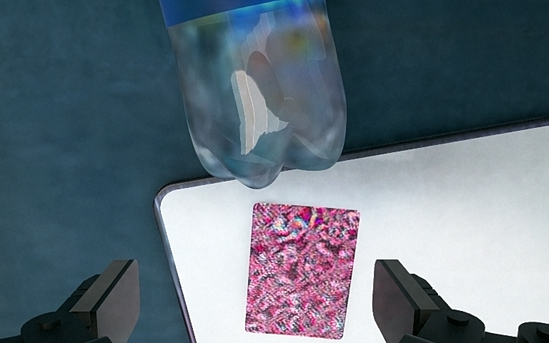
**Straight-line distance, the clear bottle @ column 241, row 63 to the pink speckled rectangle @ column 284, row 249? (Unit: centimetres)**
11.6cm.

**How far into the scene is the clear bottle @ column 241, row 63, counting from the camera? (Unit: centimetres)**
14.6cm.

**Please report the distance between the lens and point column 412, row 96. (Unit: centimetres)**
21.6cm.

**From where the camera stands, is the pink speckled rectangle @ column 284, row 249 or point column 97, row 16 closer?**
Point column 97, row 16.

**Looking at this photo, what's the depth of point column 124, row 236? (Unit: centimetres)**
23.3cm.

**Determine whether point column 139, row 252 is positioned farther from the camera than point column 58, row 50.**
Yes.

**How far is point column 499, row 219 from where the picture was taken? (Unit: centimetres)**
23.1cm.

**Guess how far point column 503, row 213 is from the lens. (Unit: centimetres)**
23.0cm.

